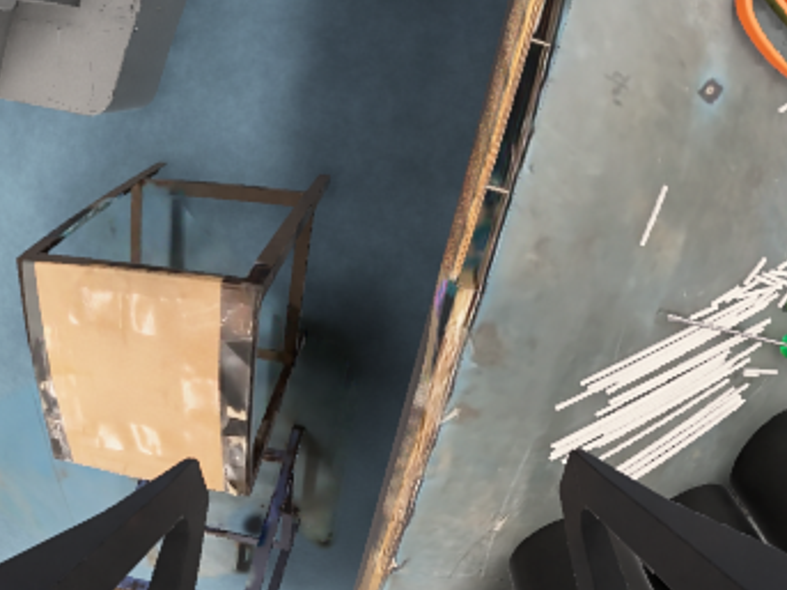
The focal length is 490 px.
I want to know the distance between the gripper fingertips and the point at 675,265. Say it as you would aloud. Two hundred nine millimetres.
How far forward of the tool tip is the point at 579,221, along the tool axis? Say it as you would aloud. One hundred thirty-seven millimetres.
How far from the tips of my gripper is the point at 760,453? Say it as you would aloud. Three hundred twenty millimetres.
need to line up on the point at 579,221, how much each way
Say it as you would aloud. Right: ninety-five millimetres, then up: thirty millimetres.
